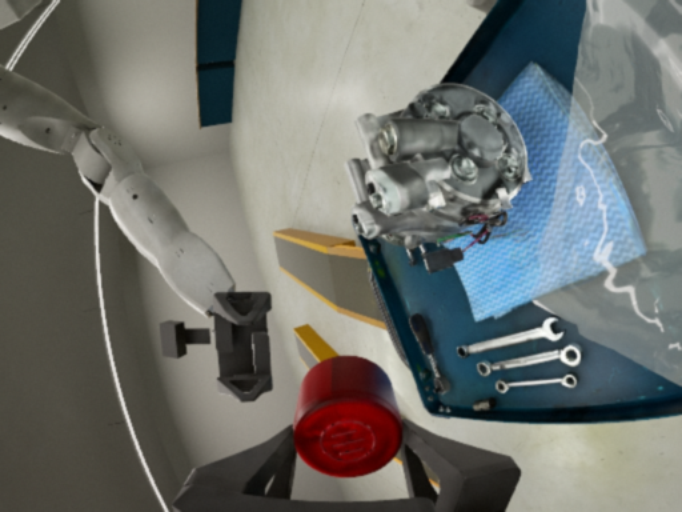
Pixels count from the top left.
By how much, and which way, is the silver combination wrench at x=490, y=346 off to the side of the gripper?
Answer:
right 18.7 centimeters
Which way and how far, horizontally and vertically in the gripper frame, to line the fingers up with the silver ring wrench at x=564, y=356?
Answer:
right 22.5 centimeters, down 2.0 centimeters
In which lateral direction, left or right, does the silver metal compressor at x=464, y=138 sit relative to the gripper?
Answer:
right
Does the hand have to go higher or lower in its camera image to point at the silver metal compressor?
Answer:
up
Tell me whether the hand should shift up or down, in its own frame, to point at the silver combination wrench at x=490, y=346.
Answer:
down
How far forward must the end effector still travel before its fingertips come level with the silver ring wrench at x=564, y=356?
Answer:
10.0 centimeters
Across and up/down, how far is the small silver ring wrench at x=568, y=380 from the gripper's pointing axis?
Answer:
right 23.7 centimeters, down 4.9 centimeters
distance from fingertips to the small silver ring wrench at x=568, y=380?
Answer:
26.1 centimeters
